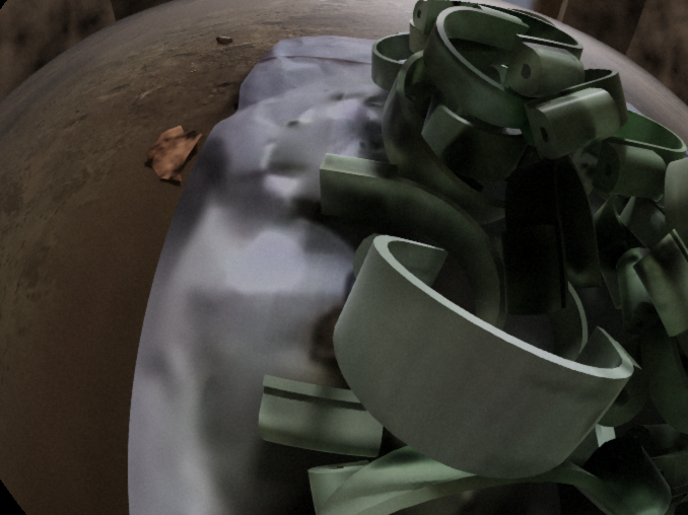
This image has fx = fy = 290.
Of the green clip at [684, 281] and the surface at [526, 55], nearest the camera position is the green clip at [684, 281].
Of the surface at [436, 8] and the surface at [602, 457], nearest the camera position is the surface at [602, 457].
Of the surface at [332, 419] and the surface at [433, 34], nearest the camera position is the surface at [332, 419].
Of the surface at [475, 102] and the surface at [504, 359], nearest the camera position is the surface at [504, 359].
